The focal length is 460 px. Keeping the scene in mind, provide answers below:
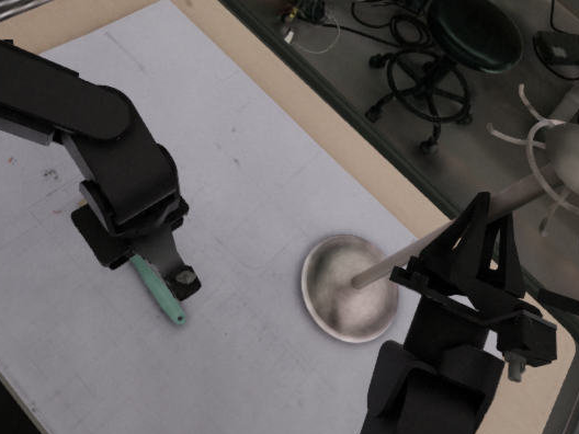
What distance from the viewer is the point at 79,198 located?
61.7cm

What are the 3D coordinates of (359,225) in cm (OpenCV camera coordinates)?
(10.6, 0.7, 71.9)

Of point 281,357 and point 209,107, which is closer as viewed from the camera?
point 281,357

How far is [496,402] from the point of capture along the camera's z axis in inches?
27.73

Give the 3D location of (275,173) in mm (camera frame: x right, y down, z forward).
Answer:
(-22, -72, 710)

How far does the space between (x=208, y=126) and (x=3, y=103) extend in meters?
0.389

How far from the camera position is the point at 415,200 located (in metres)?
0.787

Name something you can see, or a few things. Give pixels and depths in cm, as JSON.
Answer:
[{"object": "black stool", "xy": [477, 47], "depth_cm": 125.1}]

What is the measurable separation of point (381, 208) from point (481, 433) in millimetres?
330

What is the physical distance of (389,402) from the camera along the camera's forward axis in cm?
37.0

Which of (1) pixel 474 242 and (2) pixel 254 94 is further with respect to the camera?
(2) pixel 254 94

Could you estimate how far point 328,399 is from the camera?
62.3cm

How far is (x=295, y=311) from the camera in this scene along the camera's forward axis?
2.124ft

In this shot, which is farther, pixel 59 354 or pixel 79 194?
pixel 79 194

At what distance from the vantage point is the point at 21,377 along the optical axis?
21.25 inches

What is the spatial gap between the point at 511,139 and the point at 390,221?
423 mm

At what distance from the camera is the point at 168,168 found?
0.401m

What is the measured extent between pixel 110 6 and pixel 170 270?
53.7cm
